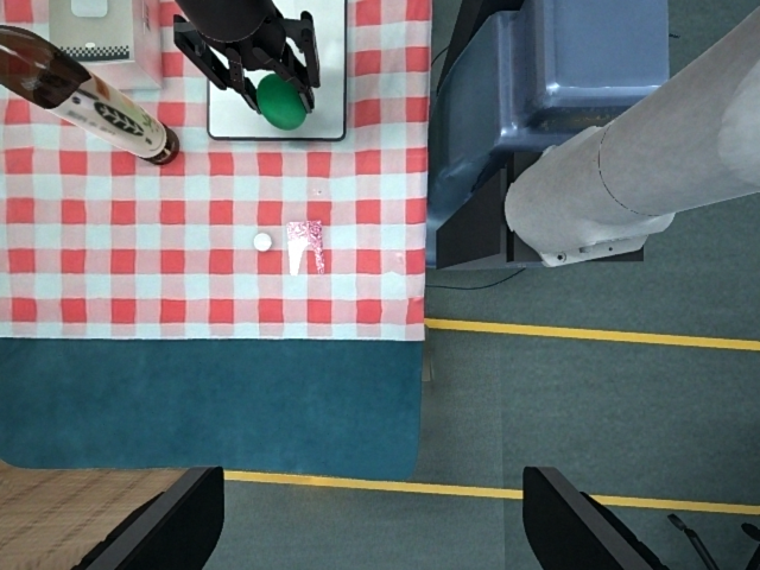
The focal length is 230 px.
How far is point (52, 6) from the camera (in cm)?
32.9
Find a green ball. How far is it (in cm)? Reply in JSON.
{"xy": [290, 109], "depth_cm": 30.0}
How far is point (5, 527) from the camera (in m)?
0.410
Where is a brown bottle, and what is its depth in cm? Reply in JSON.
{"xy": [83, 101], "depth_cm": 25.9}
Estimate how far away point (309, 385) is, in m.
0.379
